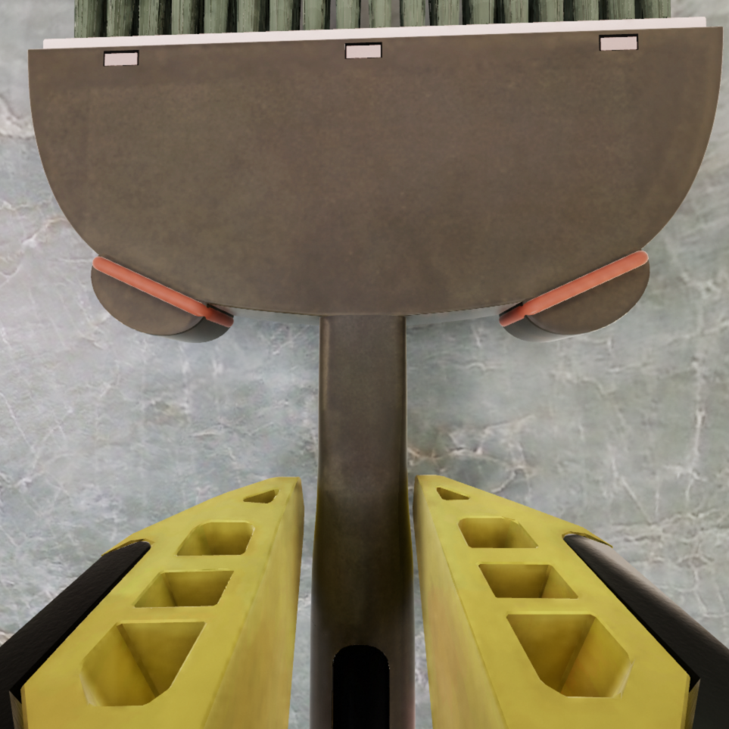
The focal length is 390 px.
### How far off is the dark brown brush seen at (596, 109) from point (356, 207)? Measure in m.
0.055 meters

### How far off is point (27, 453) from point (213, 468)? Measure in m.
0.073 meters

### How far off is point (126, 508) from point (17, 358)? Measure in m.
0.070 meters

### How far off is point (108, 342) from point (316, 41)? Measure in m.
0.120 meters

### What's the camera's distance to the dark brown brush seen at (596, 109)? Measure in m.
0.084 meters

